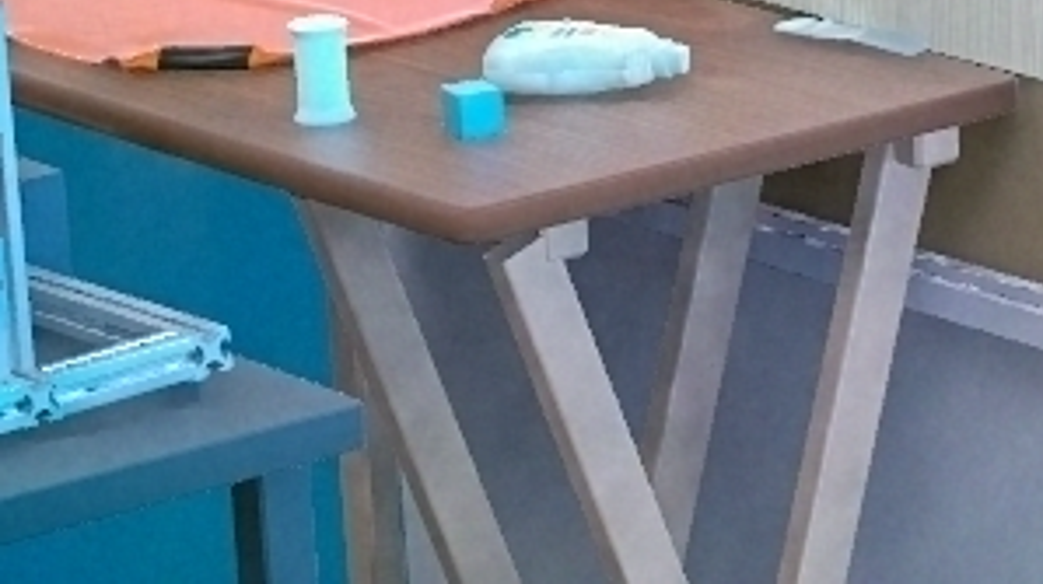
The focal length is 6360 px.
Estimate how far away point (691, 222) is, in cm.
324.1
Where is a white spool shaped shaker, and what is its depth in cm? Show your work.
Pixel: (309, 33)
Opposite edges: (316, 17), (324, 125)
Apparent size = sqrt((324 - 316)**2 + (125 - 17)**2) = 108 px
Physical size ~ 5.3 cm
Depth = focal length * physical size / apparent size = 6360 * 5.3 / 108 = 312.1 cm
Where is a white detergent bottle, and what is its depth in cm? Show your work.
Pixel: (512, 57)
Opposite edges: (483, 57), (689, 57)
Apparent size = 689 - 483 = 206 px
Physical size ~ 10.2 cm
Depth = focal length * physical size / apparent size = 6360 * 10.2 / 206 = 314.9 cm
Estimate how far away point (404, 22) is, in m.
3.295
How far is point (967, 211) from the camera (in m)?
3.182
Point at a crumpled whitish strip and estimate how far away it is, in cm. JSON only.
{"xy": [876, 40], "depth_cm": 320.2}
